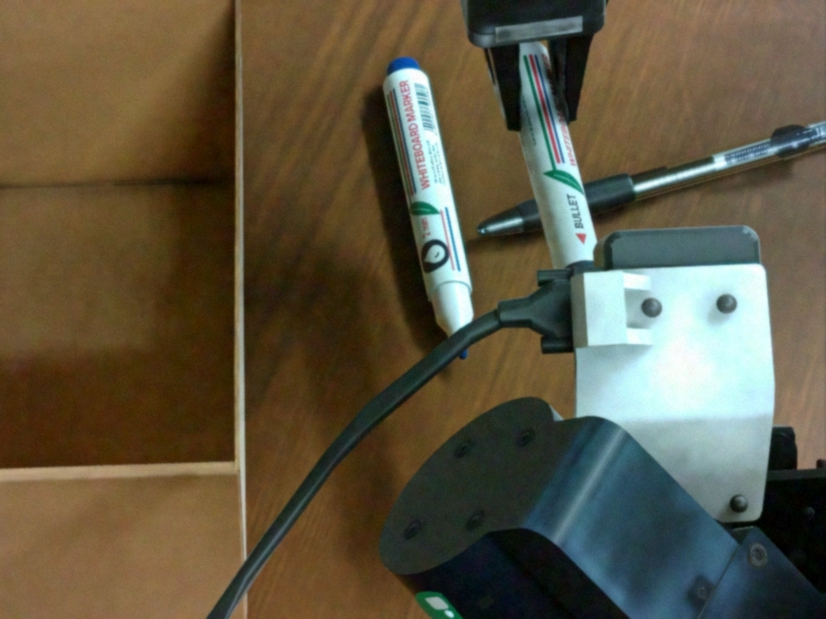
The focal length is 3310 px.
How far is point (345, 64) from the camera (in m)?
1.188
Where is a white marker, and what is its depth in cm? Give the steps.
Location: (451, 275)
Endpoints: (407, 200), (450, 191)
Size in the image = sqrt((450 - 407)**2 + (200 - 191)**2) = 44 px
True size ~ 1.5 cm
Depth = focal length * true size / size in the image = 3310 * 1.5 / 44 = 112.8 cm
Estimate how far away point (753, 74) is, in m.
1.185
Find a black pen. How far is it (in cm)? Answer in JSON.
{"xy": [623, 186], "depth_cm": 114.2}
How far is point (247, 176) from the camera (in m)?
1.158
